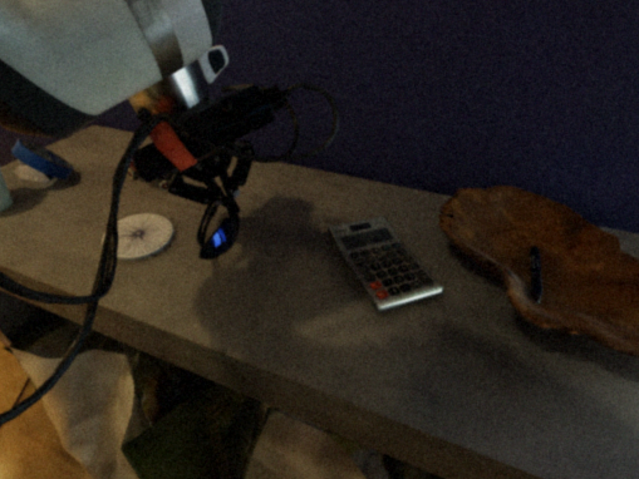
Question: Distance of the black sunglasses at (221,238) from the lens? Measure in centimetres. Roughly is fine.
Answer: 40

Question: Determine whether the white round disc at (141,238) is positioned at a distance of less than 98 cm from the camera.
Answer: yes

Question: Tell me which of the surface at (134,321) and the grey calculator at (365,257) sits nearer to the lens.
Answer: surface at (134,321)

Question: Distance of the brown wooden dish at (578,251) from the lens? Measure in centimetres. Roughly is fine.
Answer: 52

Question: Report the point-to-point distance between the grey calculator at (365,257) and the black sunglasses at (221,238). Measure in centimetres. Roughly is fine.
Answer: 20

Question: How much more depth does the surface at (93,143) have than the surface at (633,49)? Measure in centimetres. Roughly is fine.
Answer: 14

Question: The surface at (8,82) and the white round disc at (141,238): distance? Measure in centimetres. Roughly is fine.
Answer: 32

